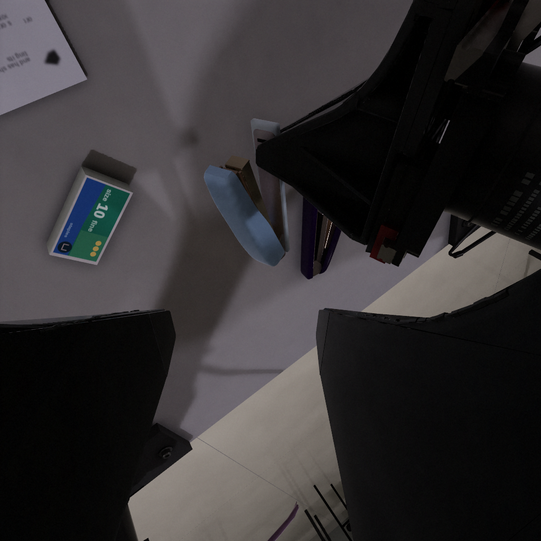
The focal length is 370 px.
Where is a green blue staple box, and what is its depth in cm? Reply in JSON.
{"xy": [105, 201], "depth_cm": 21.3}
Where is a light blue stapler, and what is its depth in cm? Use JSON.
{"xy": [254, 226], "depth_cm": 20.5}
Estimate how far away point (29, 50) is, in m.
0.168
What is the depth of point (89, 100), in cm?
19.3
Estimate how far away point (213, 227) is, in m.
0.281
